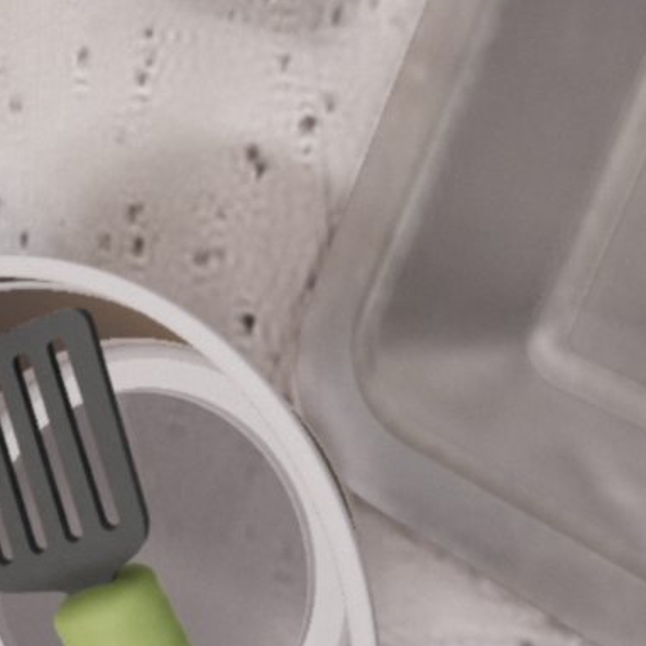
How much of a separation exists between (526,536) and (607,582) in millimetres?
14

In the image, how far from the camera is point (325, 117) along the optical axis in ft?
0.59

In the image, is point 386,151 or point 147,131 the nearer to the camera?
point 386,151

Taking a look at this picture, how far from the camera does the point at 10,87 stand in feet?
0.73

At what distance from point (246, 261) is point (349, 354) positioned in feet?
0.10

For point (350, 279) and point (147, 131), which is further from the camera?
point (147, 131)

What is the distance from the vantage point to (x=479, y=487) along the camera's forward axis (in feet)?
0.52

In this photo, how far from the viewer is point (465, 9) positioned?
162 millimetres

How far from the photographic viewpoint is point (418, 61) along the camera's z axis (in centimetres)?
16.6

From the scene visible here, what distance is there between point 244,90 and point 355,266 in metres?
0.05

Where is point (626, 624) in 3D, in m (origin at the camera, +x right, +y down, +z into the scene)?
(0.045, 0.045, 0.147)

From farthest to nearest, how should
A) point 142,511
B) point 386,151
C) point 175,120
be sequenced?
point 175,120 → point 386,151 → point 142,511

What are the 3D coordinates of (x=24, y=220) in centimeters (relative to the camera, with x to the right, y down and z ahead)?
(-7.0, -2.4, 22.0)

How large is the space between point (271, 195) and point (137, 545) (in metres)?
0.07

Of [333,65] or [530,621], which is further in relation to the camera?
[333,65]

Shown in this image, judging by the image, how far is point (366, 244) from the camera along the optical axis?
17.1cm

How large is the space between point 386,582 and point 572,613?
0.03m

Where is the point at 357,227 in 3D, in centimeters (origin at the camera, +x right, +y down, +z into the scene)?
(0.6, -1.7, 17.2)

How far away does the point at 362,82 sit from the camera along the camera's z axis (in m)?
0.17

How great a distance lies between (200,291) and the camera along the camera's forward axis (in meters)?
0.19

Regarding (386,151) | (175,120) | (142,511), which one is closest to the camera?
(142,511)

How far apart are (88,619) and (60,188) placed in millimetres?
102

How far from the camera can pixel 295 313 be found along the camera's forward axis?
0.594ft
